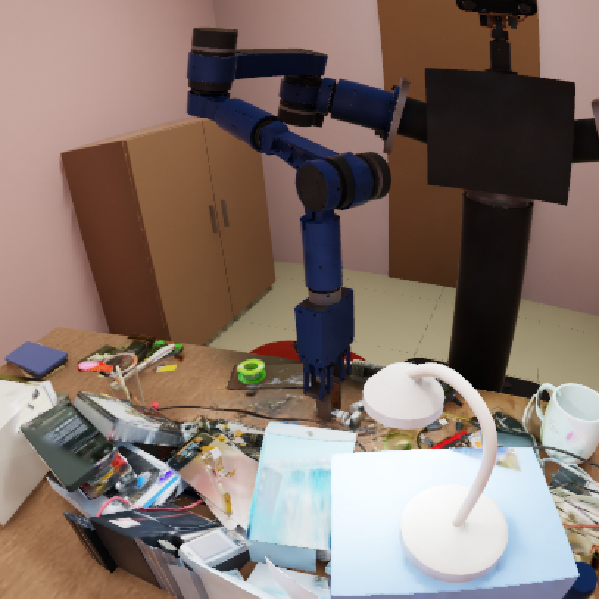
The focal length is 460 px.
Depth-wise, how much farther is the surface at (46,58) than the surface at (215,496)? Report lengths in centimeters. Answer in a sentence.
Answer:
The surface at (46,58) is farther by 115.0 centimetres.
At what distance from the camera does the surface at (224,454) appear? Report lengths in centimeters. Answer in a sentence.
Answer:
It's 55.4 centimetres away.
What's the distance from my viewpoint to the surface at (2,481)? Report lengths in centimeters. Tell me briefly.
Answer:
About 50.4 centimetres from the camera.
